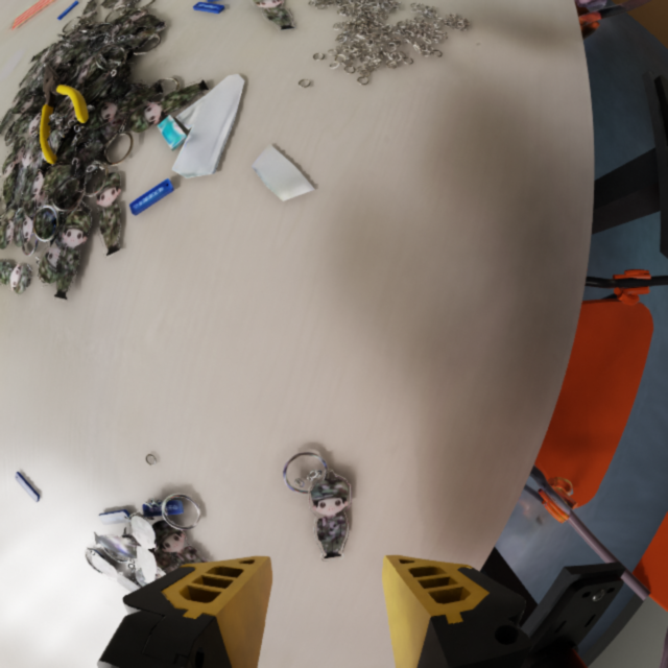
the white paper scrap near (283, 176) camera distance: 7 inches.
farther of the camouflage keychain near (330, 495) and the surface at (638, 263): The surface at (638, 263).
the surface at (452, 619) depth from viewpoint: 2 inches.
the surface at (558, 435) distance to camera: 18 inches.
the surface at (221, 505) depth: 7 inches.
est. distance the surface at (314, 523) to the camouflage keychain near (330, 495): 1 inch.
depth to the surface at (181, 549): 7 inches.
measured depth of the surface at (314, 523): 7 inches.
